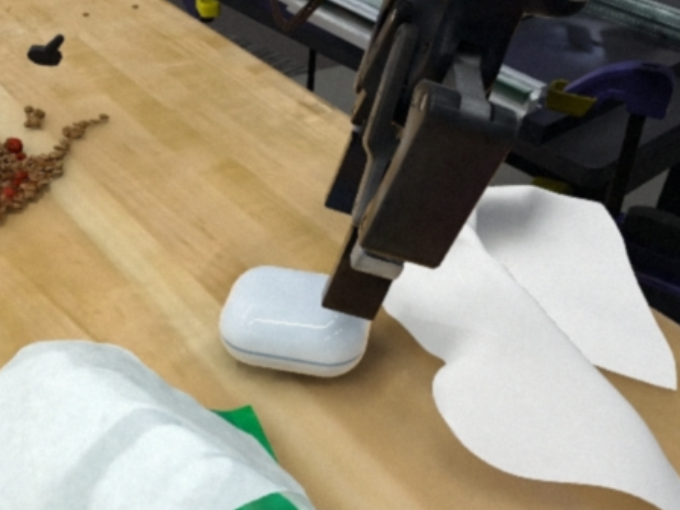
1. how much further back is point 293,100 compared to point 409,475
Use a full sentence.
From the camera, point 293,100 is more distant than point 409,475 by 25.0 cm.
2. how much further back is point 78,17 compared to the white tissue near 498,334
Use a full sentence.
From the camera, point 78,17 is more distant than the white tissue near 498,334 by 33.8 cm.
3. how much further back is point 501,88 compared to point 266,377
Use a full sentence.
From the camera, point 501,88 is more distant than point 266,377 by 30.9 cm.
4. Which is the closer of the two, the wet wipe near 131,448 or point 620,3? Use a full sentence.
Measured from the camera, the closer of the wet wipe near 131,448 and point 620,3 is the wet wipe near 131,448.
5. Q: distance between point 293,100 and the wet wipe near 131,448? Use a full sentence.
Measured in 3D, the distance from point 293,100 to the wet wipe near 131,448 is 38.5 cm.
